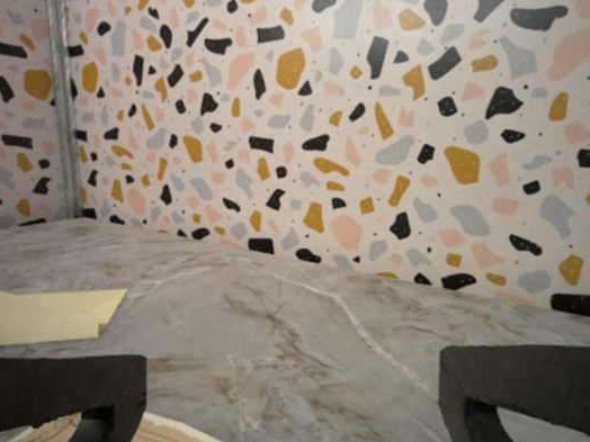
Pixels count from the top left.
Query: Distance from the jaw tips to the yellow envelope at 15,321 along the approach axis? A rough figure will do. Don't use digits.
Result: Twenty-two centimetres.
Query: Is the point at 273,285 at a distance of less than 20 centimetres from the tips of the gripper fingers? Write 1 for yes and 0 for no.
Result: 0
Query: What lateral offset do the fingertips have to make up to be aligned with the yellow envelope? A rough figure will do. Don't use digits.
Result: Left by twenty-six centimetres.
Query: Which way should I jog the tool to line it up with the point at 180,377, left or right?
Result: Left.
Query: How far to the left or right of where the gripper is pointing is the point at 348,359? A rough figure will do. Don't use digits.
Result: Right by four centimetres.
